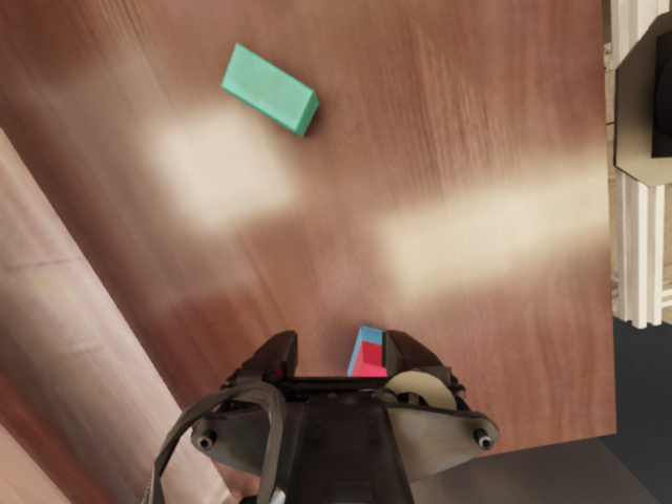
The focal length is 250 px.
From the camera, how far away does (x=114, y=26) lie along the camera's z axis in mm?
190

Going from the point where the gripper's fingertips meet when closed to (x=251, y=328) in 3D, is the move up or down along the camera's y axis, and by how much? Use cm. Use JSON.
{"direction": "down", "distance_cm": 2.2}

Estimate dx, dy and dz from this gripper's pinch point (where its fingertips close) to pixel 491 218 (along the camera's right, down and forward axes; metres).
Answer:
(0.132, -0.085, 0.069)

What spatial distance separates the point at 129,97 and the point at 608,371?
51.1 centimetres

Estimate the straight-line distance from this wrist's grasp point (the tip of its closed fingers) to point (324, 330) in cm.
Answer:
11.2

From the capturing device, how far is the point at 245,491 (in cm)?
33.4

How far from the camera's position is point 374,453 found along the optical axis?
2.50 inches

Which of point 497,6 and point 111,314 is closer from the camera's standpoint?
point 497,6

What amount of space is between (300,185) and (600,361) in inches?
13.46

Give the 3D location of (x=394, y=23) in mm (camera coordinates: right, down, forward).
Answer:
(42, -165, 181)

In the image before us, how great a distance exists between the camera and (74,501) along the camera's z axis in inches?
6.12

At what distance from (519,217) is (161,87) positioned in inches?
12.42

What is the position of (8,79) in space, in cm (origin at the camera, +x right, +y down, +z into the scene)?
(-26.7, -14.1, 20.5)

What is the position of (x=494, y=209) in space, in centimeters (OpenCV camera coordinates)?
(13.5, -3.6, 21.5)

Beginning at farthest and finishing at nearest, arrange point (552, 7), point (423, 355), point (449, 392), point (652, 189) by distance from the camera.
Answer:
point (652, 189), point (552, 7), point (423, 355), point (449, 392)

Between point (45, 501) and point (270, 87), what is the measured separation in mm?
300

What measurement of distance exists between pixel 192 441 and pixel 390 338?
9.2cm

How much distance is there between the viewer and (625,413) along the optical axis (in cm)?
45.6

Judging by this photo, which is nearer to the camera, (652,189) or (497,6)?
(497,6)

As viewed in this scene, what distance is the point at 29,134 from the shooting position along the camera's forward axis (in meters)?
0.216

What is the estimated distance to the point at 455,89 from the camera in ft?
0.627

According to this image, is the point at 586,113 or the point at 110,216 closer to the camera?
the point at 586,113

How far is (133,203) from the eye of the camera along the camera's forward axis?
229mm

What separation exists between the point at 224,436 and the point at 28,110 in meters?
0.313

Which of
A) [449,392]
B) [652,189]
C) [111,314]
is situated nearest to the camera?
[449,392]

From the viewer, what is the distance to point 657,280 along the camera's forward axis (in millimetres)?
233

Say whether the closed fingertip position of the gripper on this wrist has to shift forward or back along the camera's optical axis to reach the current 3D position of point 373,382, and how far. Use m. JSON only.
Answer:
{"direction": "back", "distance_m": 0.041}
